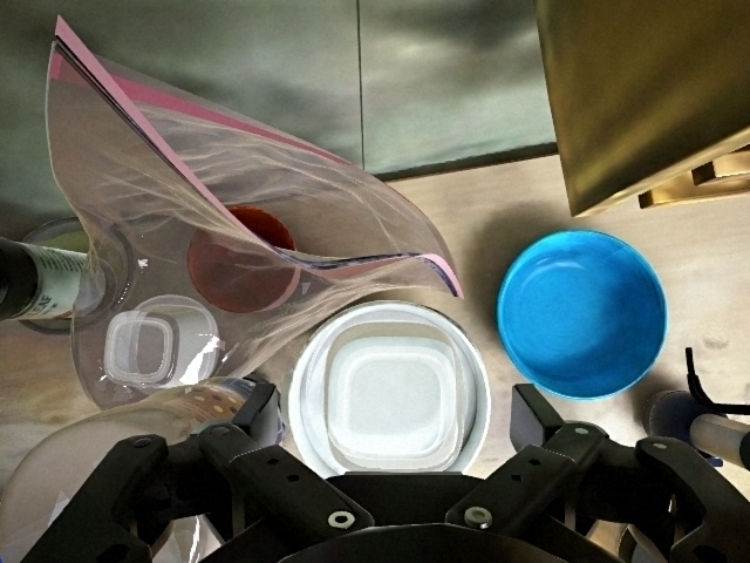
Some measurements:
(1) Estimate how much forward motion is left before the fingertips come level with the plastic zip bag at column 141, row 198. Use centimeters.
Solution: about 6 centimeters
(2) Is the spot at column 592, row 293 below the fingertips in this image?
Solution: no
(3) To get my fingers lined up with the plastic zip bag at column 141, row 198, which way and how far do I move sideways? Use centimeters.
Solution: left 12 centimeters
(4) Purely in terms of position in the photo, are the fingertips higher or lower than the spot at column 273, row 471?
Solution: higher
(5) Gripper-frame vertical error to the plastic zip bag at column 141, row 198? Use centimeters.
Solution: up 7 centimeters
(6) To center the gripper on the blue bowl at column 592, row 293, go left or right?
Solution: right
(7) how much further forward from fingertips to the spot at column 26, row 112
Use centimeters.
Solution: about 4 centimeters
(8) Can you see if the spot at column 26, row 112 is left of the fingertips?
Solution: yes
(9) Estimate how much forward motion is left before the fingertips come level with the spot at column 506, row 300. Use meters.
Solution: about 0.19 meters
